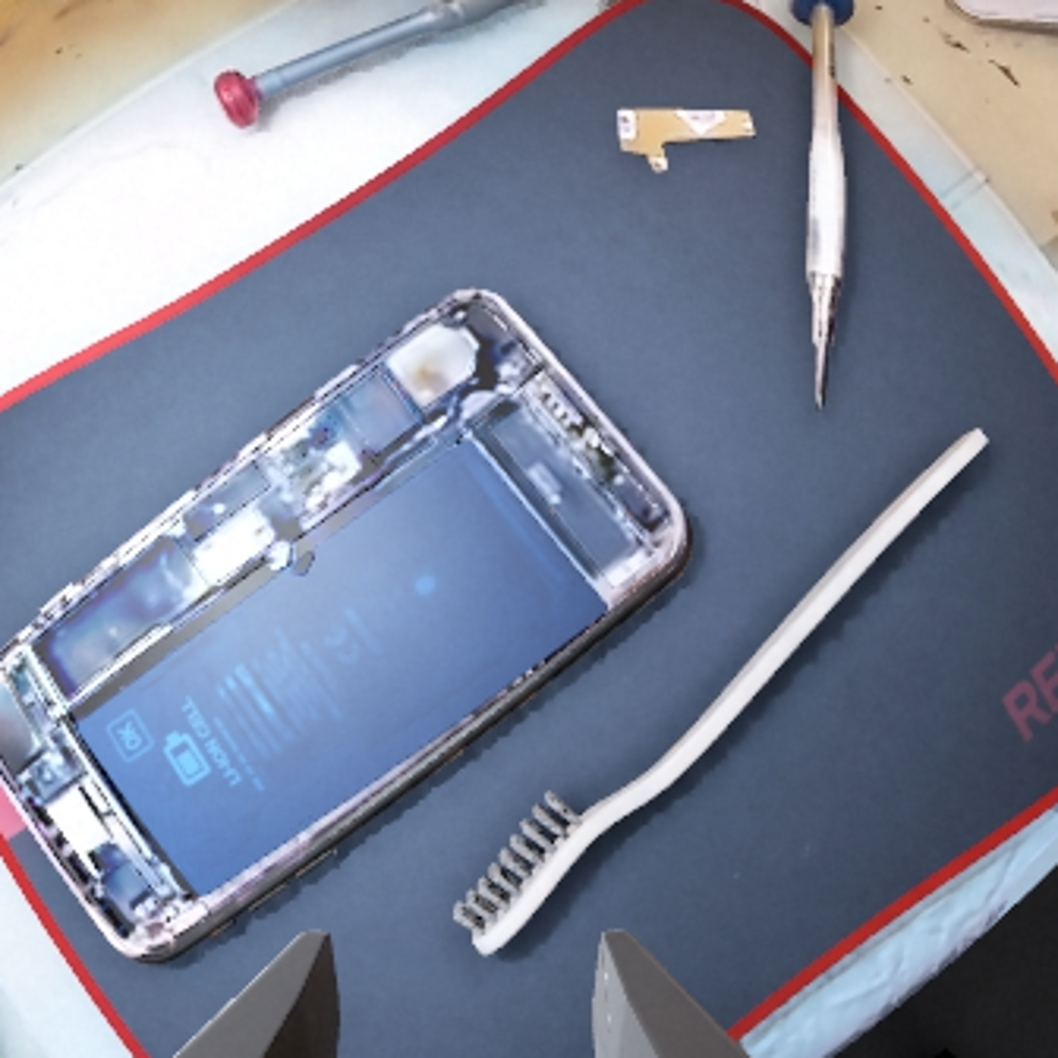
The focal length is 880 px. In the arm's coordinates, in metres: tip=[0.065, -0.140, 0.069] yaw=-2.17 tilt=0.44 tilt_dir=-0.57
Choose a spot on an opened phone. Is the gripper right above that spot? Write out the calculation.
Opened phone: at (272, 665)
Where the gripper would land: (476, 828)
Error right in the picture ≈ -0.043 m
Error up in the picture ≈ 0.034 m
Picture right, in the arm's axes = (cos(yaw), sin(yaw)) = (cos(-2.17), sin(-2.17)) = (-0.564, -0.826)
Picture up, in the arm's axes = (-sin(yaw), cos(yaw)) = (0.826, -0.564)
Move = error right · picture right + error up · picture up = -0.043 · (-0.564, -0.826) + 0.034 · (0.826, -0.564) = (0.052, 0.016) m
New position = tip + move = (0.065, -0.140) + (0.052, 0.016) = (0.117, -0.124) m
Distance to move = √(0.052² + 0.016²) = 0.054 m
Lined up (within 0.02 m)? 0.054 ≥ 0.02, so no
